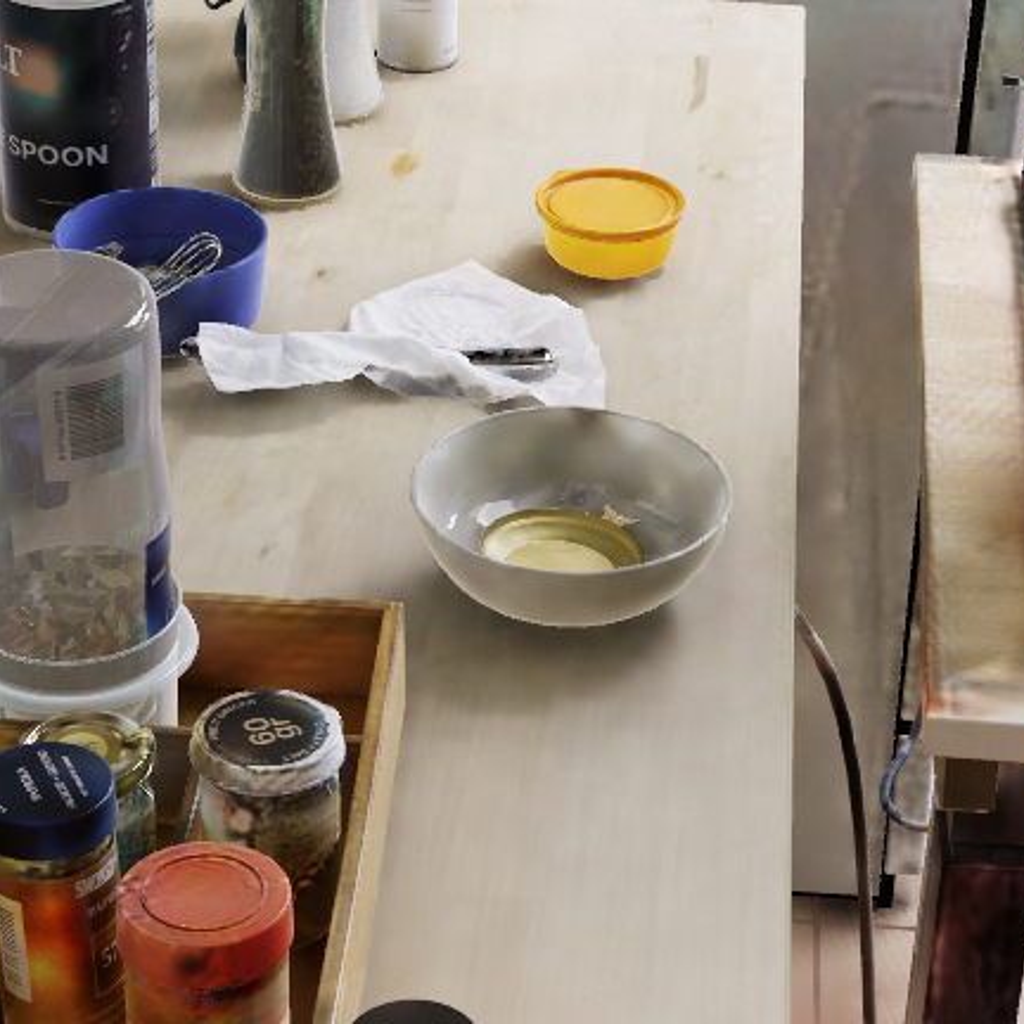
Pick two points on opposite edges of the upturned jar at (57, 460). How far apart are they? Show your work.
Physical size ≈ 15.7 cm
Edge pixels: (40, 249), (74, 660)
Size in pixels = √((74 - 40)² + (660 - 249)²) = 412 px
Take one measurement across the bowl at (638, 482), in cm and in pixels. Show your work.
Physical size ≈ 13.7 cm
Edge pixels: (415, 515), (729, 515)
Size in pixels = 729 - 415 = 314 px
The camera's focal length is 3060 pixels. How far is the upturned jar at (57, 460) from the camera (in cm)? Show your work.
Depth = focal length · physical size / size in pixels = 3060 · 15.7 / 412 = 116.6 cm
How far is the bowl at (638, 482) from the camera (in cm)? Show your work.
Depth = focal length · physical size / size in pixels = 3060 · 13.7 / 314 = 133.5 cm
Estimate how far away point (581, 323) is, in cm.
156.9
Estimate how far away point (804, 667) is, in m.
2.495
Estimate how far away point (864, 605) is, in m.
2.462
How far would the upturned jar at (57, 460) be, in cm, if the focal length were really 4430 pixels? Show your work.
Depth = focal length · physical size / size in pixels = 4430 · 15.7 / 412 = 168.8 cm
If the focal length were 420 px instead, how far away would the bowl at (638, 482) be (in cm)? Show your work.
Depth = focal length · physical size / size in pixels = 420 · 13.7 / 314 = 18.3 cm
